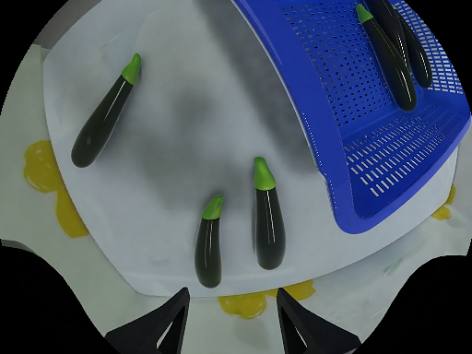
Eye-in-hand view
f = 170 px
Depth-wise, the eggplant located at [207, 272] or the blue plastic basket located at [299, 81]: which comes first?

The blue plastic basket.

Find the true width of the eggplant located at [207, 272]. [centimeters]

3.2 cm.

